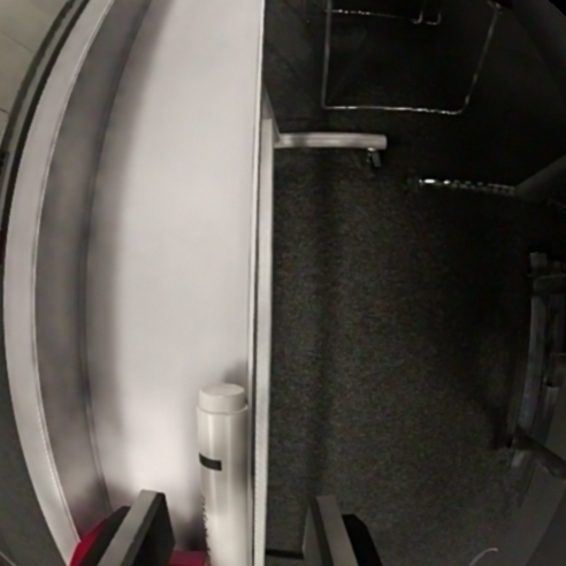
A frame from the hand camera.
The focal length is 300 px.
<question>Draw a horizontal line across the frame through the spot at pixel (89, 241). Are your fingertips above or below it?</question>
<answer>below</answer>
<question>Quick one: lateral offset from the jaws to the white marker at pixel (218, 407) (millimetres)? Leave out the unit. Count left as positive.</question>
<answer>+5</answer>
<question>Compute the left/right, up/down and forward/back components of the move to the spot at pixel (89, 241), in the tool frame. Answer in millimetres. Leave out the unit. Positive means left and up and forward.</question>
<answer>+61, +89, +34</answer>
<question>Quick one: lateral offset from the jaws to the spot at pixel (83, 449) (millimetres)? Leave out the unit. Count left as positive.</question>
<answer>+66</answer>
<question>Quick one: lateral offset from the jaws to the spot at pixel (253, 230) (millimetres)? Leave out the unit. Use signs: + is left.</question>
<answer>-5</answer>
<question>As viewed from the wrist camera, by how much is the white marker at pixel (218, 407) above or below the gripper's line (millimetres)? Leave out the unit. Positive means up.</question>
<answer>+36</answer>
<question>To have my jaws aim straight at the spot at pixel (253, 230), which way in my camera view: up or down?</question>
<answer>up</answer>
